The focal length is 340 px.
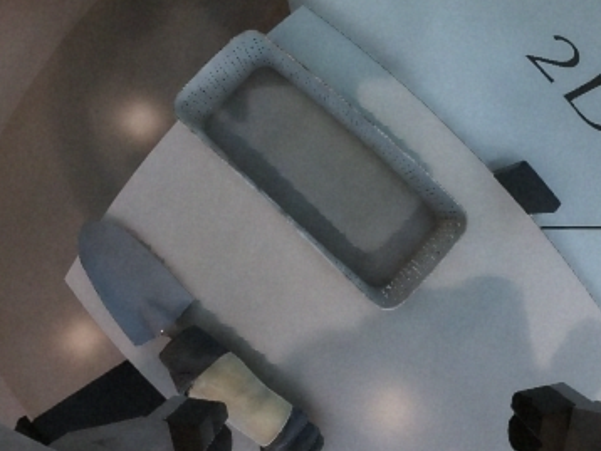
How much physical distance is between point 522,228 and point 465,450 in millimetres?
248

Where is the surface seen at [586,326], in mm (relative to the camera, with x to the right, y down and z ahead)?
(311, 111, 273)

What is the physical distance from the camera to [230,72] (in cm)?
28.9

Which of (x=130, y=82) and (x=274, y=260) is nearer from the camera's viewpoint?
(x=274, y=260)

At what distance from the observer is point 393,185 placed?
0.971 ft

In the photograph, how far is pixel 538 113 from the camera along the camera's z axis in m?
0.18

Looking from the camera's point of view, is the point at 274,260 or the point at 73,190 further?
the point at 73,190

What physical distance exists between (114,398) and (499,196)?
0.69 metres

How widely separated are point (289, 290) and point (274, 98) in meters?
0.18

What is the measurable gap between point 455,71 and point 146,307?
33.2 cm

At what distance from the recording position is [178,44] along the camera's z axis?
3.703 ft

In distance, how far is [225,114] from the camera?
12.33 inches

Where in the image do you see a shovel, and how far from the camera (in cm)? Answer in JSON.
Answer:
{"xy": [252, 408], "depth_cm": 25.7}

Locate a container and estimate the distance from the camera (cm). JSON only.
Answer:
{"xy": [314, 188], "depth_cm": 30.3}

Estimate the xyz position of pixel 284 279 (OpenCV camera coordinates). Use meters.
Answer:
(-0.015, 0.048, 0.308)

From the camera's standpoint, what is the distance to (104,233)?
1.021 ft

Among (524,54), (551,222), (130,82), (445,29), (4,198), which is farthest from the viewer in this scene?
(4,198)

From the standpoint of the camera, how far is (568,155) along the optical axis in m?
0.18

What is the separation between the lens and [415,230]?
0.29 meters
